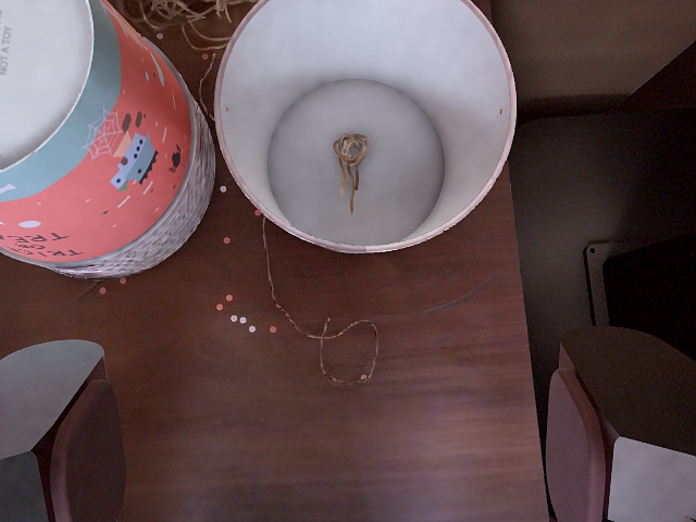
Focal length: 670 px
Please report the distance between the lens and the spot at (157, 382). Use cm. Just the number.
47.8
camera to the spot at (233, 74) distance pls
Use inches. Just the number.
15.1
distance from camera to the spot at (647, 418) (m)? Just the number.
0.108
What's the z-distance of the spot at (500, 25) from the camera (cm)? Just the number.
72.8
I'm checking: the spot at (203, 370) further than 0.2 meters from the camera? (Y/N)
Y
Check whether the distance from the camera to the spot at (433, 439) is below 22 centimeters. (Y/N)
N
